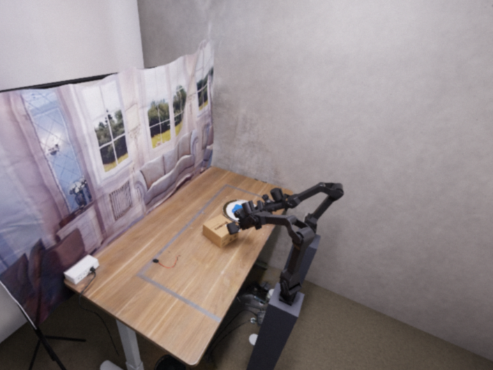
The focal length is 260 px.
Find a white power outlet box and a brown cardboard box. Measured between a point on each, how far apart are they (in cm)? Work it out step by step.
White power outlet box: at (86, 264), depth ≈ 126.5 cm
Brown cardboard box: at (211, 232), depth ≈ 148.1 cm
Offset in the image plane ≈ 61.8 cm
Depth offset = 148.1 - 126.5 = 21.6 cm
Distance = √(offset in the image plane² + depth offset²) = √(61.8² + 21.6²) = 65.5 cm
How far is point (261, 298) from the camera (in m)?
1.857
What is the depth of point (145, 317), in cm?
111.6
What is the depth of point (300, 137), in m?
1.837
